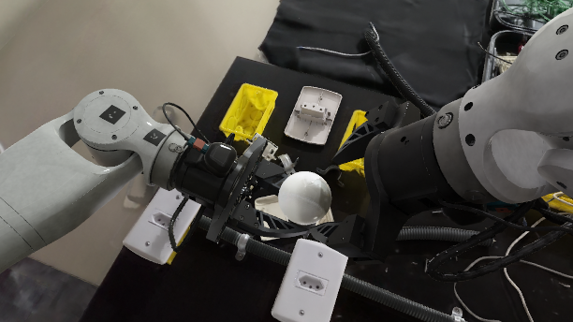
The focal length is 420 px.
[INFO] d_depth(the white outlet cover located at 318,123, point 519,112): 54 centimetres
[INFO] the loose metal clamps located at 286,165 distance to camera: 70 centimetres
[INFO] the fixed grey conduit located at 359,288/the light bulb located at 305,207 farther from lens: the fixed grey conduit
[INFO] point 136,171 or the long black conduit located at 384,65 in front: point 136,171
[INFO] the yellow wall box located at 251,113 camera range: 78 centimetres
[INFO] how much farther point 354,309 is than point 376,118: 21 centimetres
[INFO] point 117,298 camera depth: 62 centimetres
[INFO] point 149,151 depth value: 48 centimetres
